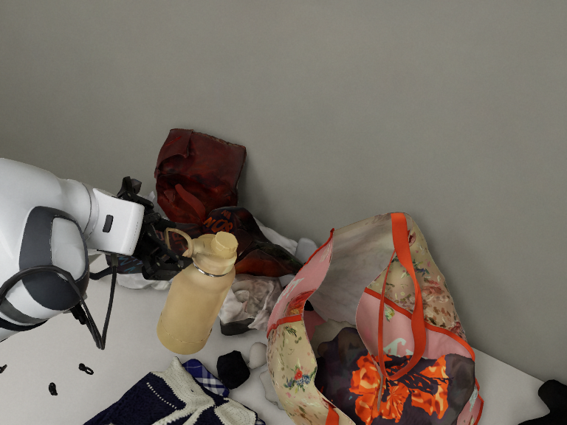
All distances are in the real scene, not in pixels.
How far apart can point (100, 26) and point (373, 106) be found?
28.79 inches

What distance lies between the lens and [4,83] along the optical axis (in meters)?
1.73

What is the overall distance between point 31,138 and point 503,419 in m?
1.67

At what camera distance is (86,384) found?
1.18m

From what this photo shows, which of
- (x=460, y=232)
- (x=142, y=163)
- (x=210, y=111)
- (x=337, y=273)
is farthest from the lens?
(x=142, y=163)

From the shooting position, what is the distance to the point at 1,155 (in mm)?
2051

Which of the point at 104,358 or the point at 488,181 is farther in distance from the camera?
the point at 104,358

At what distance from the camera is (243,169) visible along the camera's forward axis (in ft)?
4.48

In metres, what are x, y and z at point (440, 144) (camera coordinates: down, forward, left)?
(-0.129, 1.025, -0.299)

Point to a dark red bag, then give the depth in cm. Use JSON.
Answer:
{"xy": [204, 179], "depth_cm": 133.6}

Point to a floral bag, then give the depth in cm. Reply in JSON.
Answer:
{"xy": [382, 280], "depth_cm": 104.5}

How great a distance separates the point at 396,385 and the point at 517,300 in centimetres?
35.3

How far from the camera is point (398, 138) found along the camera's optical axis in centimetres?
106.5

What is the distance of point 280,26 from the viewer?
1.05 metres

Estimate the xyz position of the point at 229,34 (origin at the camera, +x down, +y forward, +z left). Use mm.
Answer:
(-375, 1131, 112)

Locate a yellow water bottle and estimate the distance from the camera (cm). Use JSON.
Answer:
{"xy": [183, 327], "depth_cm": 93.2}

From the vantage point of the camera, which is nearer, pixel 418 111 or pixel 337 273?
pixel 418 111

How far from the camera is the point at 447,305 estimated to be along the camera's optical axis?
3.580 ft

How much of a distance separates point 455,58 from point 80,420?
102.1 centimetres

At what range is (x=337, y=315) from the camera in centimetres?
127.1
